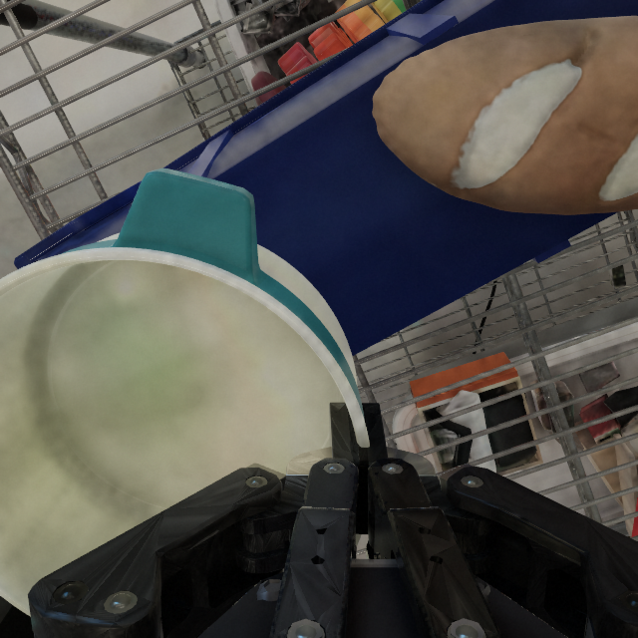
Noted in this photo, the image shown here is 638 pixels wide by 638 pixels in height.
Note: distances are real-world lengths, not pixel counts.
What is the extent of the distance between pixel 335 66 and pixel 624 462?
60.3 cm

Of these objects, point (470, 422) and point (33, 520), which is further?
point (470, 422)

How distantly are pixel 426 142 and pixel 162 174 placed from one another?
10.2 centimetres

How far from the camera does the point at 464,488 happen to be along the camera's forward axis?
0.15 meters

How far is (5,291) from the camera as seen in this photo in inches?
6.64

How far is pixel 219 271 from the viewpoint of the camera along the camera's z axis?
0.16 m

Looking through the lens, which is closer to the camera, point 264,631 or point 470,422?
point 264,631

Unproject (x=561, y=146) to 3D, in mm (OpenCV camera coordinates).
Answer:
(78, -56, 214)

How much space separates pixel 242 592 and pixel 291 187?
0.551ft

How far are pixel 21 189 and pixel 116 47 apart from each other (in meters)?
0.32

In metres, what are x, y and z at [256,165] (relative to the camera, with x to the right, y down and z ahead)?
(-0.025, -0.062, 0.272)

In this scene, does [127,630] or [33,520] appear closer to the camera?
[127,630]

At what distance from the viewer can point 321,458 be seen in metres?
0.18

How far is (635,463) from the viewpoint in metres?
0.46

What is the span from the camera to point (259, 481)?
6.03 inches

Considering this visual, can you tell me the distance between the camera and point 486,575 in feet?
0.52

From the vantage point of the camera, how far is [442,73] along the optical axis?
218 mm
